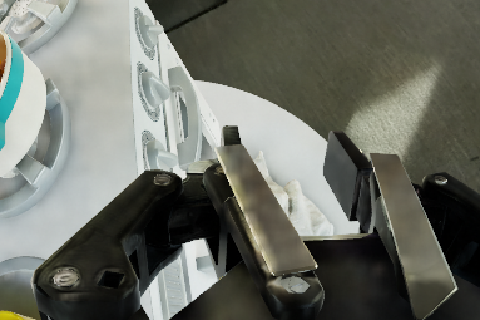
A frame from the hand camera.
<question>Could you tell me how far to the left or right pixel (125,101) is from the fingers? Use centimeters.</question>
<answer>Left 10 cm</answer>
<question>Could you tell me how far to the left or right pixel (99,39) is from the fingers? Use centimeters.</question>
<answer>Left 14 cm</answer>
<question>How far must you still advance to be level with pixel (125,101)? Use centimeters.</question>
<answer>15 cm</answer>
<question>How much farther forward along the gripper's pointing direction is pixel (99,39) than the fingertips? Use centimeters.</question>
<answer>21 cm</answer>
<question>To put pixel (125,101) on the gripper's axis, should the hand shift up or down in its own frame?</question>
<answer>Down</answer>
